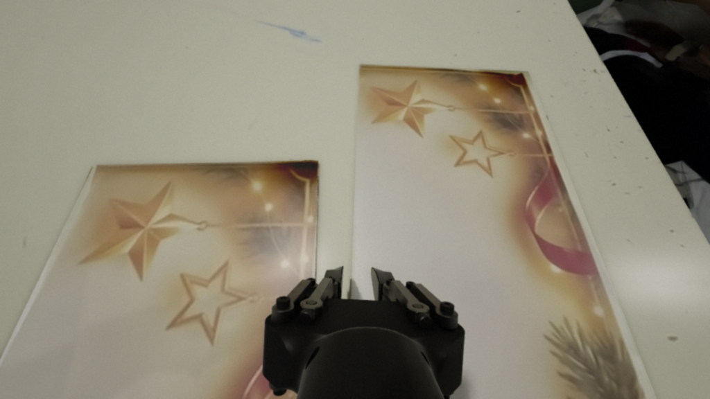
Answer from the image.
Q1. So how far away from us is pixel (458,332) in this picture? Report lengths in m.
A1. 0.11 m

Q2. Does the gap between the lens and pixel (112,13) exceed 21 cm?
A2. yes

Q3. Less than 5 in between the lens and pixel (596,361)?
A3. no

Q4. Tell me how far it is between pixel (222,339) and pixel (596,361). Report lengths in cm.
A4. 36 cm

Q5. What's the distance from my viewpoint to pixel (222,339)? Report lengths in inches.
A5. 9 in

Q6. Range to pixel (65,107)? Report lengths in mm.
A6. 345 mm

